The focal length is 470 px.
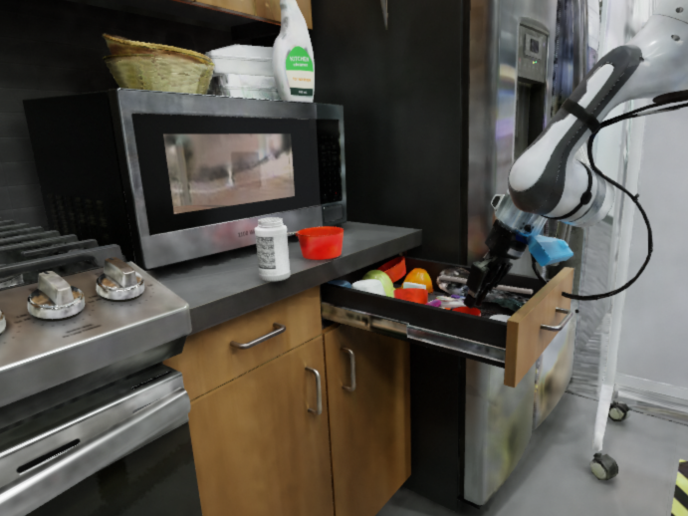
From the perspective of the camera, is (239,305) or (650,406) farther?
(650,406)

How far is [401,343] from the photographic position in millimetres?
1249

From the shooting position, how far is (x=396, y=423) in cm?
128.4

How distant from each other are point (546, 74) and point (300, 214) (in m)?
0.744

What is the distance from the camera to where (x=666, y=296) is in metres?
1.363

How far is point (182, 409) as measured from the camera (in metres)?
0.612

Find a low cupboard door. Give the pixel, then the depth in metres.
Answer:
(376, 418), 1.198 metres

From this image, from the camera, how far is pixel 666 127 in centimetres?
127.4

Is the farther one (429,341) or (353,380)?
(353,380)

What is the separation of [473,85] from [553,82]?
0.424 m

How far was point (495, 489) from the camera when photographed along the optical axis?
130.9 centimetres

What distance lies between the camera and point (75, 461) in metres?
0.507

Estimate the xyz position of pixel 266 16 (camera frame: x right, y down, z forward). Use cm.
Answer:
(-17.6, -56.4, 113.3)

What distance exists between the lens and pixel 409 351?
1.289 meters

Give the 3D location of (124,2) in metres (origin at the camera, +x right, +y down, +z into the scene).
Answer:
(-0.503, -0.595, 1.168)

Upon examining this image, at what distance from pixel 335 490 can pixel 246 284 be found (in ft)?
1.946

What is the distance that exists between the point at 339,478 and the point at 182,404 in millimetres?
622

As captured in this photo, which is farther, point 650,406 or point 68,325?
point 650,406

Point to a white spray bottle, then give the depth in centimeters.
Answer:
(296,81), 109.0 centimeters
